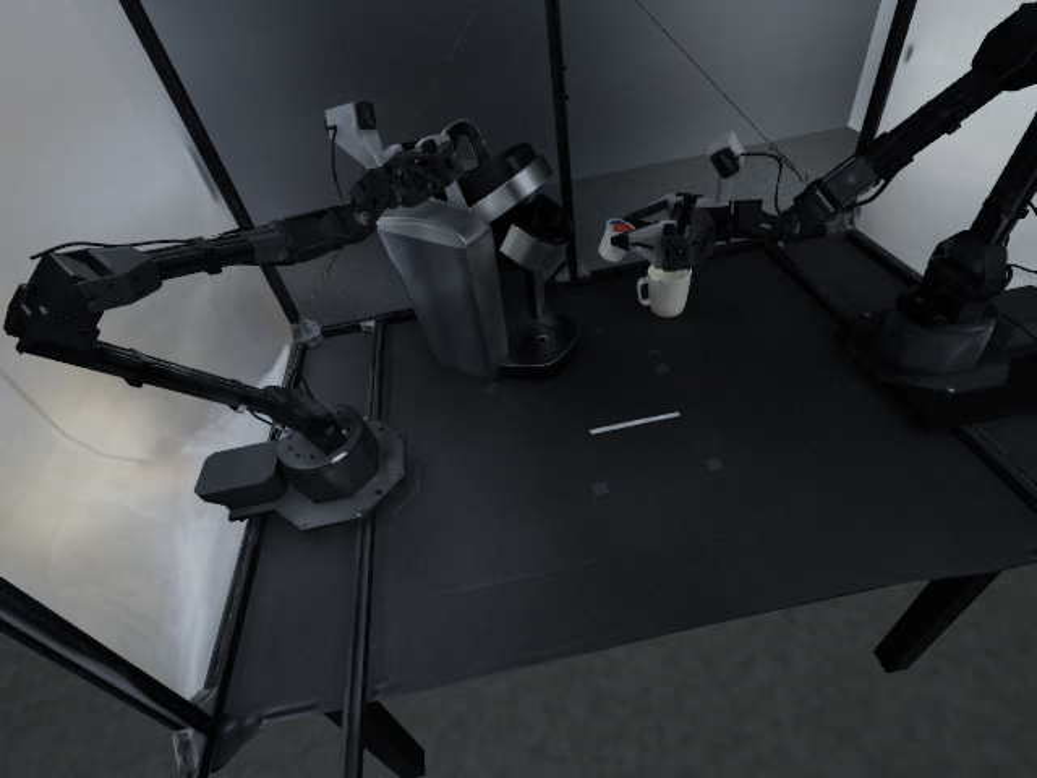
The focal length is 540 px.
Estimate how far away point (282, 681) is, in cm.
64.5
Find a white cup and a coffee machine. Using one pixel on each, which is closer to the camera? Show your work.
White cup: pixel (661, 292), depth: about 100.6 cm
Coffee machine: pixel (454, 277), depth: about 83.5 cm
Depths: 83.5 < 100.6
Answer: coffee machine
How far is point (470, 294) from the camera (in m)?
0.84
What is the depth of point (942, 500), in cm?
70.2
